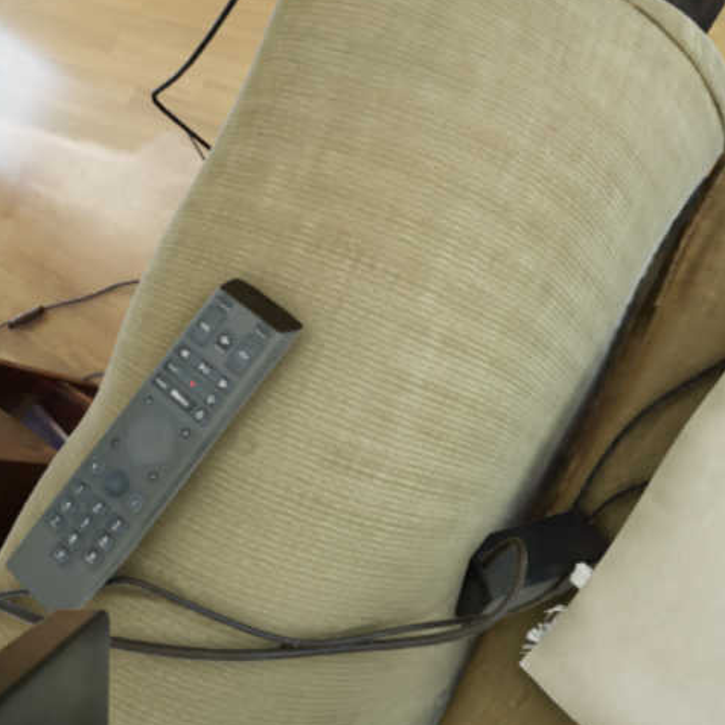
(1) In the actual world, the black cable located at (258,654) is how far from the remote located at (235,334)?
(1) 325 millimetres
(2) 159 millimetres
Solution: (2) 159 millimetres
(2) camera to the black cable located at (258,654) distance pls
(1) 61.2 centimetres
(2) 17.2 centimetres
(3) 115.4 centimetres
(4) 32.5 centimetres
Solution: (4) 32.5 centimetres
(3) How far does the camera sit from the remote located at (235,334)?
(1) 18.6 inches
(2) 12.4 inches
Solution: (2) 12.4 inches
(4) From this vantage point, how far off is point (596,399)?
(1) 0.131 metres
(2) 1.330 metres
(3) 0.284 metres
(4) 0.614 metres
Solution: (4) 0.614 metres
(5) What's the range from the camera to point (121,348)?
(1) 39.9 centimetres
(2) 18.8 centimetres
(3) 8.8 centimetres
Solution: (1) 39.9 centimetres
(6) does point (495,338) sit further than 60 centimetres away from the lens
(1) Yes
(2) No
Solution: (2) No
